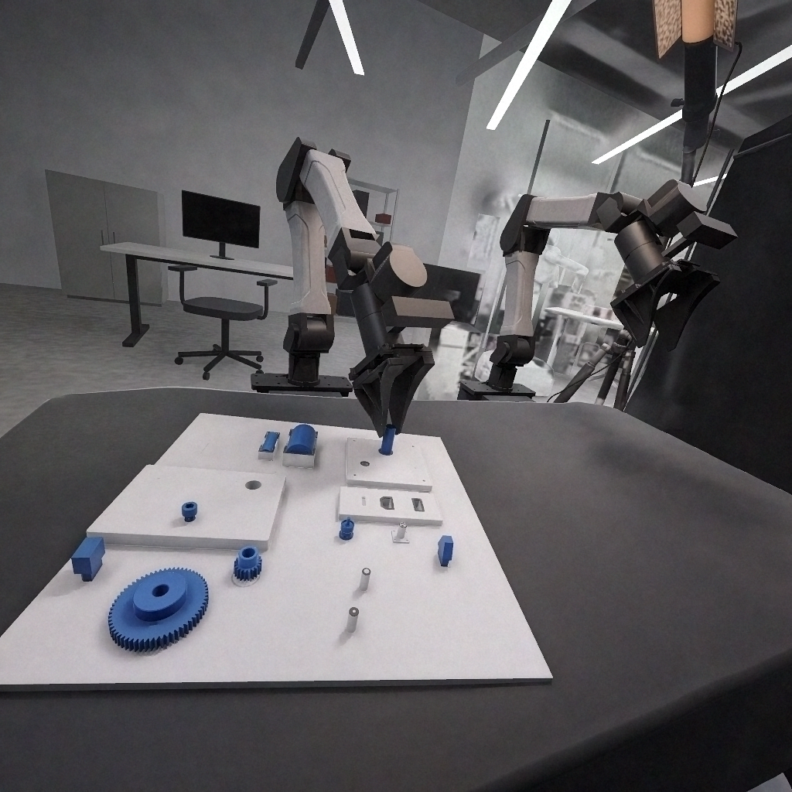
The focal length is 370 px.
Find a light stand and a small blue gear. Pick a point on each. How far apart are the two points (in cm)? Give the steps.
Light stand: at (698, 22), depth ≈ 57.6 cm
Small blue gear: at (245, 564), depth ≈ 31.0 cm
Difference in the image plane ≈ 93.5 cm
Depth difference = 57.6 − 31.0 = 26.6 cm
Distance = √(difference in the image plane² + depth difference²) = √(93.5² + 26.6²) = 97.2 cm
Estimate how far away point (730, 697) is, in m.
0.309
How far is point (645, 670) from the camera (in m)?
0.302
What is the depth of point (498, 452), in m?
0.634
